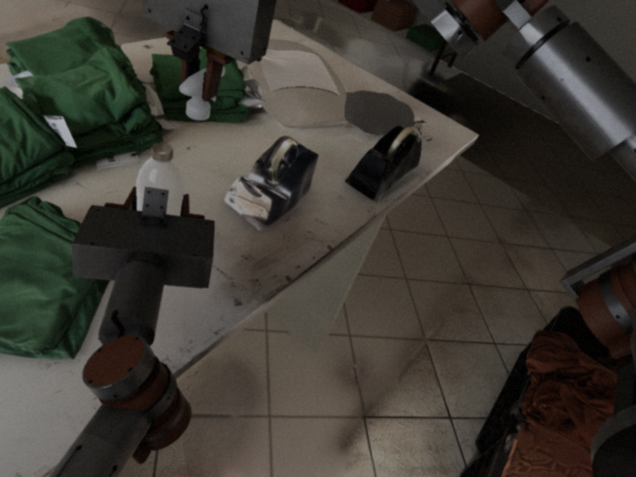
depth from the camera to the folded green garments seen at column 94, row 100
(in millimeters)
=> 780 millimetres.
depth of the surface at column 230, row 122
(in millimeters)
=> 1020 millimetres.
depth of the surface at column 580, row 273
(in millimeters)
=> 523 millimetres.
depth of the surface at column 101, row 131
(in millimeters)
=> 793 millimetres.
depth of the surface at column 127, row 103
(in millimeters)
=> 785 millimetres.
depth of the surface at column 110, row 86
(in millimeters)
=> 803 millimetres.
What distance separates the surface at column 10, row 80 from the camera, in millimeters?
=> The camera is 821 millimetres from the surface at column 10, row 80.
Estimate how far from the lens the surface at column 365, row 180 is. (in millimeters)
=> The depth is 943 millimetres.
